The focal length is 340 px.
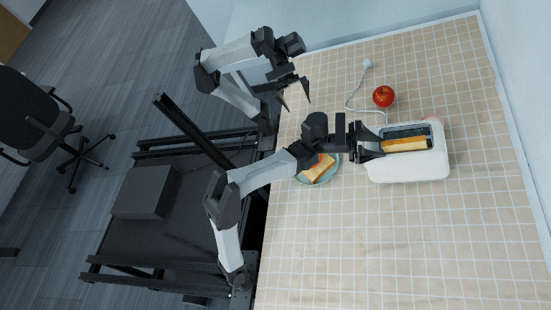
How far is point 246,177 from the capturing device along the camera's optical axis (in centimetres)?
81.7

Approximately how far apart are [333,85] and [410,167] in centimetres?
57.4

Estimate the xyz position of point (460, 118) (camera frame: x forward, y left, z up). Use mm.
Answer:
(1111, -608, 122)

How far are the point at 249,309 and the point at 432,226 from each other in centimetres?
60.0

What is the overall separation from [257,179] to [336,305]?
1.446 feet

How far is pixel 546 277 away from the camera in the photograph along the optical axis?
807mm

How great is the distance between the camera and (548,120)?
77.9cm

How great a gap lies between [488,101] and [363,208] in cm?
53.9

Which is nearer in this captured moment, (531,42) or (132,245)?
(531,42)

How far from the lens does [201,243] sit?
129.6cm

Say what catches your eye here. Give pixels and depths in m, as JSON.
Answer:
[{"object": "toasted bread slice", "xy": [387, 146], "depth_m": 0.935}, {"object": "white power cord", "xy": [366, 65], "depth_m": 1.356}, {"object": "red apple", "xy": [384, 95], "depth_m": 1.196}, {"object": "light blue-green plate", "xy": [301, 176], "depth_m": 1.227}]

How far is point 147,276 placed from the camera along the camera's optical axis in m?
1.723

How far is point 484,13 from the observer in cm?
125.6

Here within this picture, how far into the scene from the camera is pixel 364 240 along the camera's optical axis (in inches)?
40.26

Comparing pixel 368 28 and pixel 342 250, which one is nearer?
pixel 342 250

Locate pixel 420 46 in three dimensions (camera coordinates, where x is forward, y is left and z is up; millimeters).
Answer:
(1339, -576, 431)

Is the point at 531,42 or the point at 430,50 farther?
the point at 430,50

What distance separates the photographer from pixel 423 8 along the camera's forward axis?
1.403 m
